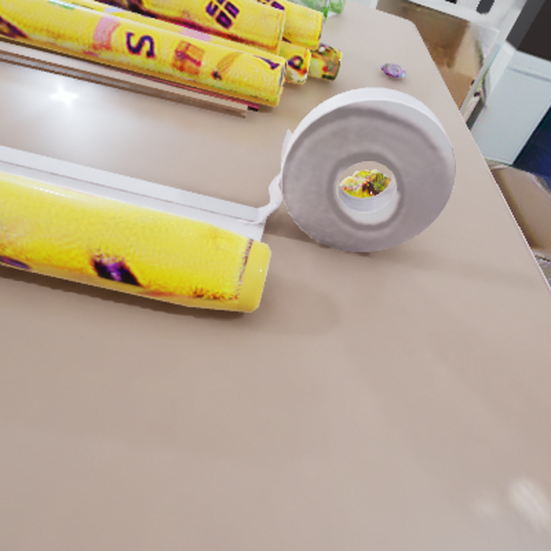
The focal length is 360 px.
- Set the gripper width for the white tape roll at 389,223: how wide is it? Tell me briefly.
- The white tape roll at 389,223: about 7.2 cm.
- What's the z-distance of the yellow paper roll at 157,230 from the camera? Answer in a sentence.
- It's roughly 11.5 cm from the lens.
